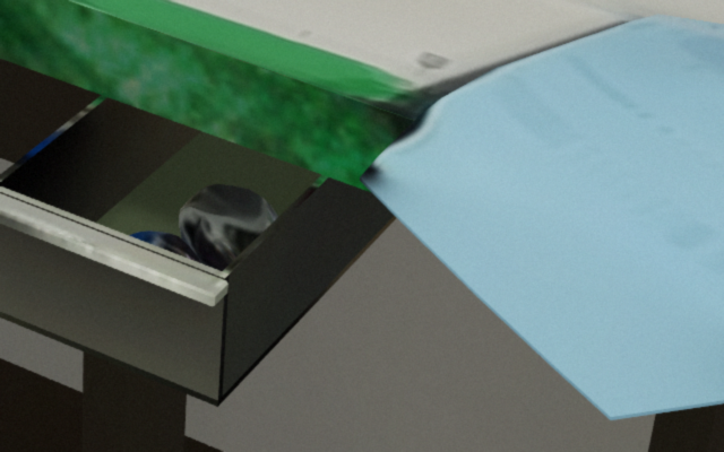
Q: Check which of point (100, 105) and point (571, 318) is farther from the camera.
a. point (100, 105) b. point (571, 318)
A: a. point (100, 105)
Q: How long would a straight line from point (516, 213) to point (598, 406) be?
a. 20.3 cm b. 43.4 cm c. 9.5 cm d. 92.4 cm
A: c. 9.5 cm
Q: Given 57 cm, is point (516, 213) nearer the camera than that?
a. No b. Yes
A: a. No
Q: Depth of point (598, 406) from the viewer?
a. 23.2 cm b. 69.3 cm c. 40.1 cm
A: b. 69.3 cm
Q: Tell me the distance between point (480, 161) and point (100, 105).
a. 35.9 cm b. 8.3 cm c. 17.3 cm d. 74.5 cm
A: c. 17.3 cm
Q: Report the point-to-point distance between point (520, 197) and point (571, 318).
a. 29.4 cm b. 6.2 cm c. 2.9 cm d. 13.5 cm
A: b. 6.2 cm
